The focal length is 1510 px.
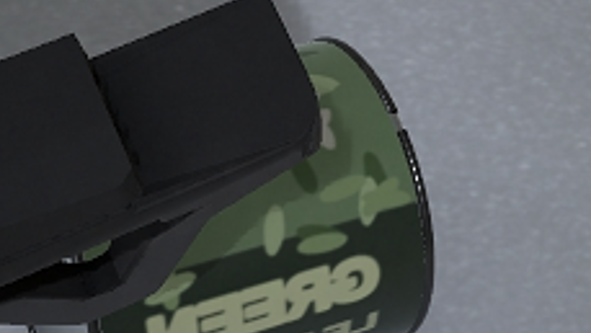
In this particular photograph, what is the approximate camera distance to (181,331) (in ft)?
1.017

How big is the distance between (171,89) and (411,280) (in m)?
0.168

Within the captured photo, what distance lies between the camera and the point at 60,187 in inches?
6.28

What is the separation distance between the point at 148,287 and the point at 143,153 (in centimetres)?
6.7

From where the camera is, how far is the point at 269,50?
171mm

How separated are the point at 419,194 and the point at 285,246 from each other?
0.106ft

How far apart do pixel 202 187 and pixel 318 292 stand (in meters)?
0.158

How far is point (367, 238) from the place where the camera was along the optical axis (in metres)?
0.322

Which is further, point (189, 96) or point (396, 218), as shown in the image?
point (396, 218)

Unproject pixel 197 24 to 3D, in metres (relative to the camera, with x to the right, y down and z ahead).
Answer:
(-0.011, -0.016, 0.174)

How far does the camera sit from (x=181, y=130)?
0.552ft

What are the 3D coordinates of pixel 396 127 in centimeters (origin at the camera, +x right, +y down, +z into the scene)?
(2.2, -0.8, 32.8)

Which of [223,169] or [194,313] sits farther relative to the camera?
[194,313]

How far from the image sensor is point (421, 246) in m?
0.328

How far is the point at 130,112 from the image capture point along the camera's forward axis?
0.170 m

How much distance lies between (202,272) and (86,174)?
15.0 cm

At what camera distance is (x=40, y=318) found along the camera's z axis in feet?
0.726

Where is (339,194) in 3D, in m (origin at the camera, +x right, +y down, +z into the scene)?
(0.009, 0.006, 0.320)

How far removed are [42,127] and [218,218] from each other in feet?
0.488

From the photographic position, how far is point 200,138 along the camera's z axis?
0.168 meters
